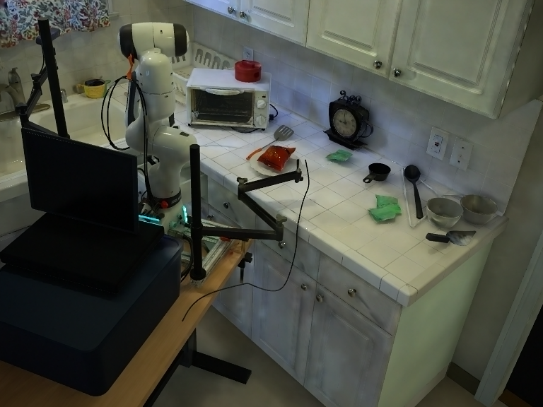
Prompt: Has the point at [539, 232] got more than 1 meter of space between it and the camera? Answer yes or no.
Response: yes

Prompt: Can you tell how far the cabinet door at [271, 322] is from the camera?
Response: 2.33 meters

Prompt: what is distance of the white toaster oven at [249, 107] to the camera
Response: 2.42 meters

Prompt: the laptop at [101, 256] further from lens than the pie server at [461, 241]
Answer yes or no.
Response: no

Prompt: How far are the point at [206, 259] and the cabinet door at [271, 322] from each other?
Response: 0.60 meters

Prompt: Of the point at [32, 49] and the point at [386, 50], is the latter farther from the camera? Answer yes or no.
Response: no

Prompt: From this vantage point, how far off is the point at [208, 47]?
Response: 3.00 meters

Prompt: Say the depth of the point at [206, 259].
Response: 1.87 meters

